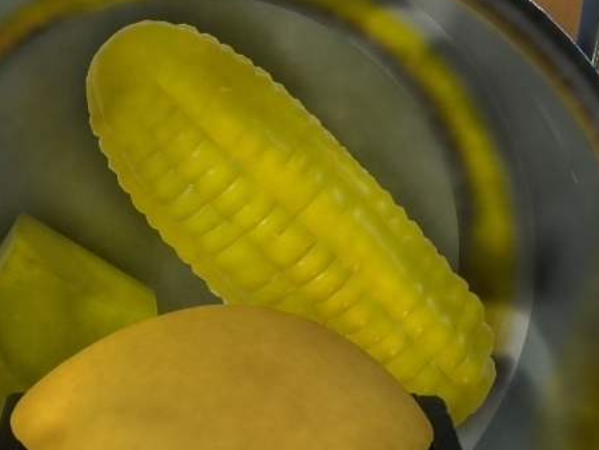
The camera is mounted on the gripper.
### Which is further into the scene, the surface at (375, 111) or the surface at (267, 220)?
The surface at (375, 111).

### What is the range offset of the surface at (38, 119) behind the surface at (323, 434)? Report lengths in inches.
2.5 inches.

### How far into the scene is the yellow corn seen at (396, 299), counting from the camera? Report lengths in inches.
9.0 inches.

